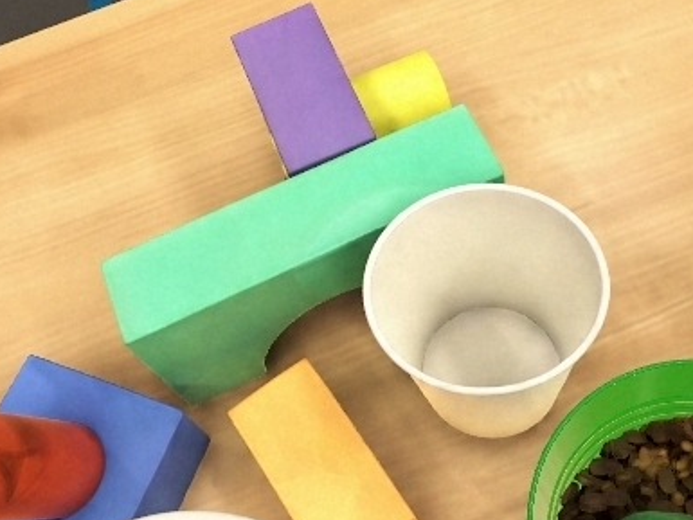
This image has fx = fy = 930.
[request] How much is the distance from the long green block at (200, 340) to the green bowl at (618, 405)?
[1] 0.8in
[2] 6.2in
[3] 3.1in
[4] 1.6in
[reply] 2
[request] How much is the distance from the white cup at (474, 324) to the purple block at (308, 78)?
[1] 1.6in
[2] 8.2in
[3] 4.8in
[4] 2.8in
[reply] 3
[request] How much is the distance from the point at (389, 385) to the point at (463, 295)?
[1] 2.8in
[2] 1.9in
[reply] 2
[request] How much is the distance from the point at (382, 483) to the point at (206, 272)?
[1] 3.9in
[2] 2.8in
[3] 2.0in
[reply] 1
[request] How much is the distance from the point at (130, 263) to the point at (551, 119)?
[1] 5.1in
[2] 8.2in
[reply] 2
[request] For this image, determine the depth of the green bowl at (618, 405).
[1] 6.5in
[2] 27.4in
[3] 13.3in
[4] 56.4in
[reply] 3
[request] the camera and the long green block at (200, 340) more than 30in apart?
[1] Yes
[2] No
[reply] 2
